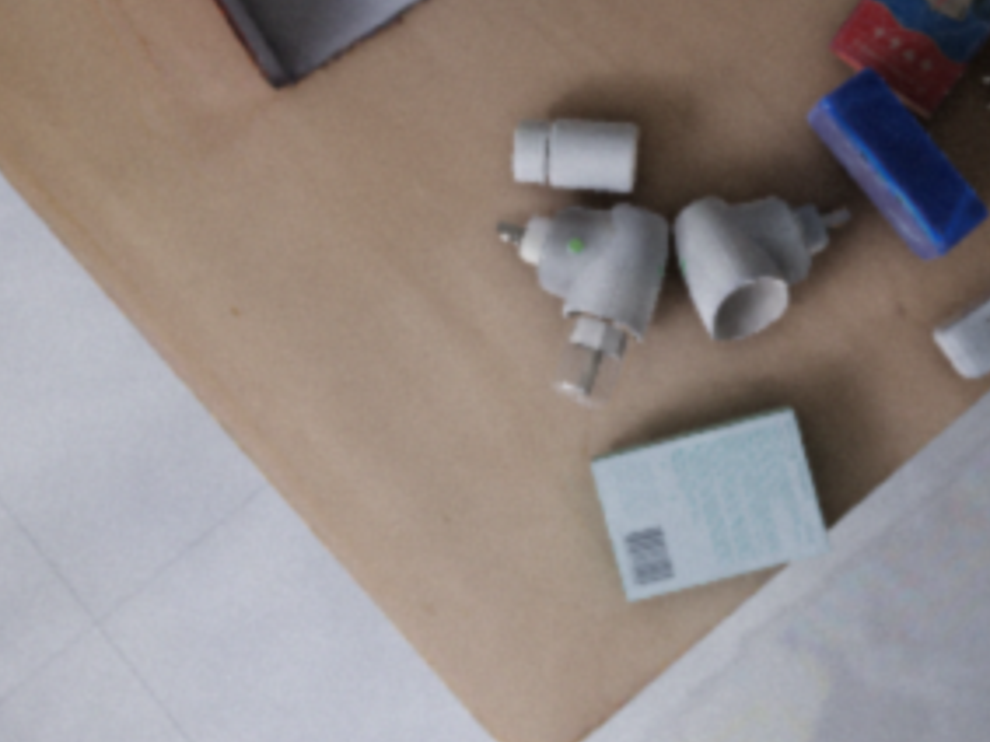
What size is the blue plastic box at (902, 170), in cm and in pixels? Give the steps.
Physical size ≈ 8.8 cm
Edges: (836, 89), (959, 240)
Apparent size = √((959 − 836)² + (240 − 89)²) = 195 px
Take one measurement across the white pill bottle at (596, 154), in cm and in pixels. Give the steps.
Physical size ≈ 4.3 cm
Edges: (546, 151), (636, 158)
Apparent size = √((636 − 546)² + (158 − 151)²) = 90 px
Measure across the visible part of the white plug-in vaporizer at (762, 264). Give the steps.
Physical size ≈ 6.2 cm
Edges: (762, 200), (762, 325)
Apparent size = 325 − 200 = 125 px
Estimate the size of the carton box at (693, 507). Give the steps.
Physical size ≈ 10.0 cm
Edges: (609, 529), (811, 477)
Apparent size = √((811 − 609)² + (529 − 477)²) = 209 px
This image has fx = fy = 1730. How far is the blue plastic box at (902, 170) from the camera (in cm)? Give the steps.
Depth = focal length × physical size / apparent size = 1730 × 8.8 / 195 = 78.1 cm
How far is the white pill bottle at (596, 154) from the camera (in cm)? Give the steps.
Depth = focal length × physical size / apparent size = 1730 × 4.3 / 90 = 82.7 cm
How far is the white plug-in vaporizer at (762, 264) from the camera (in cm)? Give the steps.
Depth = focal length × physical size / apparent size = 1730 × 6.2 / 125 = 85.8 cm
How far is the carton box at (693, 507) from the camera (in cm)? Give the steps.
Depth = focal length × physical size / apparent size = 1730 × 10.0 / 209 = 82.8 cm
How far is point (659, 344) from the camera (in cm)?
85.7
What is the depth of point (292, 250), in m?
0.874
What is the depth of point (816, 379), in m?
0.849
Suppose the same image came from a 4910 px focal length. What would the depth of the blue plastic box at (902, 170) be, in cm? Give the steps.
Depth = focal length × physical size / apparent size = 4910 × 8.8 / 195 = 221.6 cm
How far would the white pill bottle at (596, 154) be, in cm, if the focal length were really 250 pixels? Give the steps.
Depth = focal length × physical size / apparent size = 250 × 4.3 / 90 = 11.9 cm
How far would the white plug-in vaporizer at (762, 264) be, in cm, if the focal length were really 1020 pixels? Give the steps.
Depth = focal length × physical size / apparent size = 1020 × 6.2 / 125 = 50.6 cm
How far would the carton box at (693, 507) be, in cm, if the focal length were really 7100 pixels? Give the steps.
Depth = focal length × physical size / apparent size = 7100 × 10.0 / 209 = 339.7 cm
